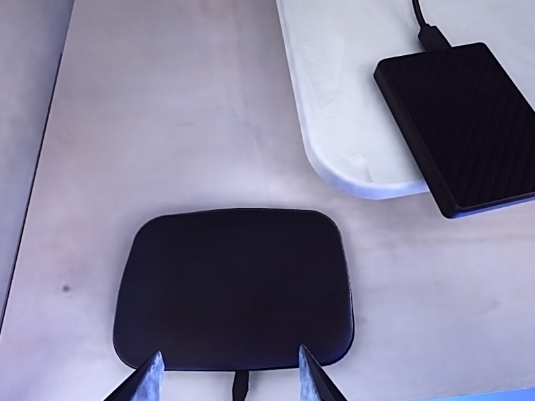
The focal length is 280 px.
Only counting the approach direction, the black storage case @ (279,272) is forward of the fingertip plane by 72 mm.
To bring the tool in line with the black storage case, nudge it right.
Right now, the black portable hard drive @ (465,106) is 200 mm from the gripper tips.
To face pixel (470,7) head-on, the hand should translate 187 mm right and 168 mm up.
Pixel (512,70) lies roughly 274 mm from the fingertips.
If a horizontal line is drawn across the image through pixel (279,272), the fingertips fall below it.
